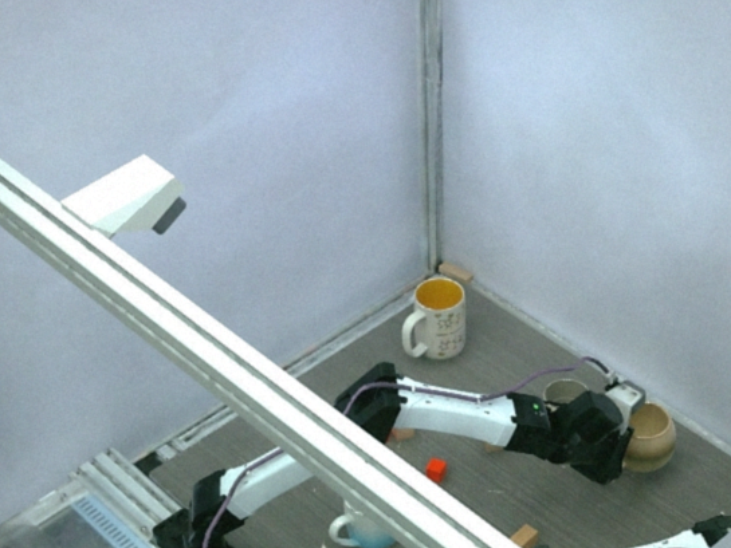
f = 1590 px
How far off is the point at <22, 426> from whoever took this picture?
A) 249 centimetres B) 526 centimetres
A) 249 centimetres
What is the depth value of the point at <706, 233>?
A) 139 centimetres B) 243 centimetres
B) 243 centimetres
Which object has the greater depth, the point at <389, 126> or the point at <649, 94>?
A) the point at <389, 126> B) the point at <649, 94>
A) the point at <389, 126>
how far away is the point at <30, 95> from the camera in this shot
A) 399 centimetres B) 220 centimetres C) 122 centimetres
B) 220 centimetres
